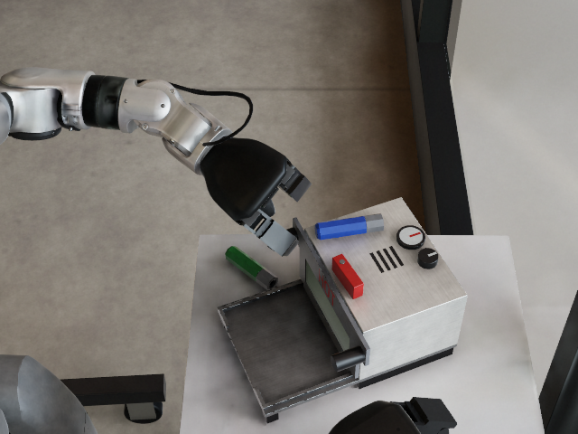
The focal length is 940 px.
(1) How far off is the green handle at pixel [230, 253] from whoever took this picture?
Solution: Its depth is about 1.17 m.
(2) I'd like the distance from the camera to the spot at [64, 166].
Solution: I'd estimate 2.34 m.
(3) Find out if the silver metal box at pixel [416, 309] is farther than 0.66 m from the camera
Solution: yes
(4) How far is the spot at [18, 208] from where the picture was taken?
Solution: It's 2.25 m away.
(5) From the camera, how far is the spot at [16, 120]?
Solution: Roughly 1.00 m from the viewpoint.
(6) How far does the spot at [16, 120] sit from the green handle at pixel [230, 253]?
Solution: roughly 0.32 m
